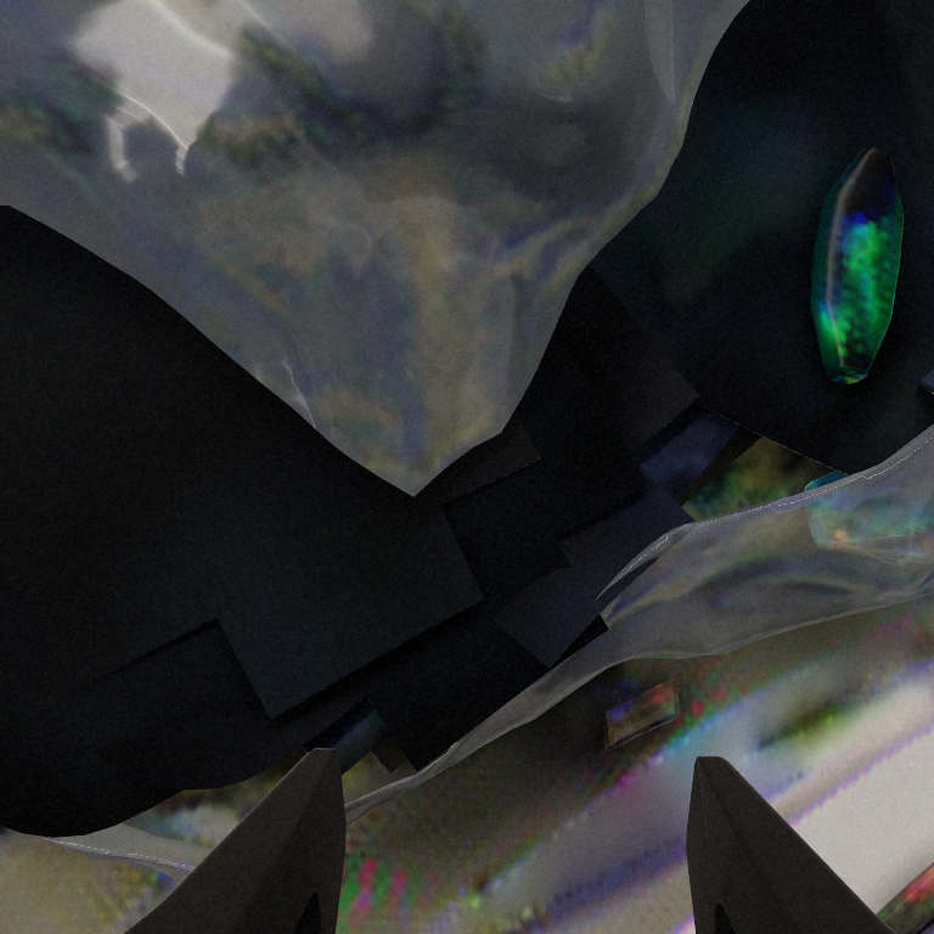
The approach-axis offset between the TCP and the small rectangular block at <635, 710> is eighty-nine millimetres.
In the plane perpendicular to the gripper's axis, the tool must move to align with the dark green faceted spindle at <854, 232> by seventy-nine millimetres right and thirty-one millimetres up.
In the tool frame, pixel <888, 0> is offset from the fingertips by one hundred two millimetres right, seventy-nine millimetres up and two hundred nineteen millimetres forward.
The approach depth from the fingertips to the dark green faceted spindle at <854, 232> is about one hundred fifty millimetres.
